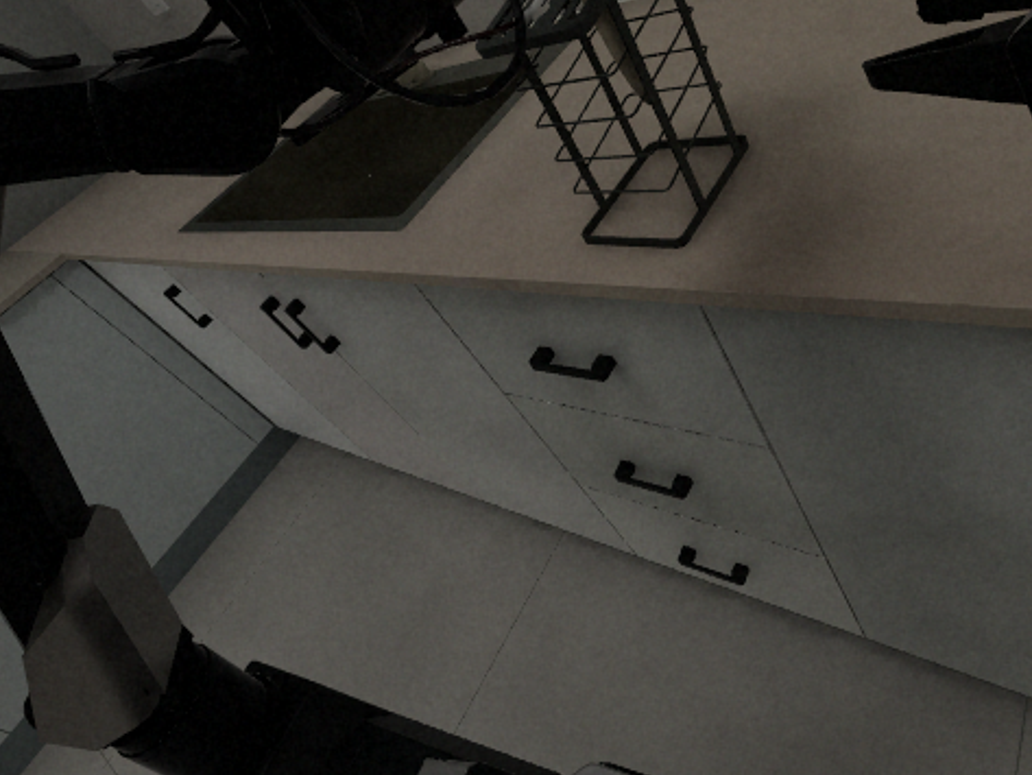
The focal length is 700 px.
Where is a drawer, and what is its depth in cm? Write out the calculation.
Pixel: (749, 564)
Edges: (597, 507), (846, 596)
Span in the image = √((846 - 597)² + (596 - 507)²) = 264 px
True span ≈ 37.1 cm
Depth = focal length · true span / span in the image = 700 · 37.1 / 264 = 98.4 cm
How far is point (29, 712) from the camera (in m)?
0.456
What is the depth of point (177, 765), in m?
0.506
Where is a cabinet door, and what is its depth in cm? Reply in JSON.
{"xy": [450, 398], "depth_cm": 104.3}
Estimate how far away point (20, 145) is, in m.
0.309
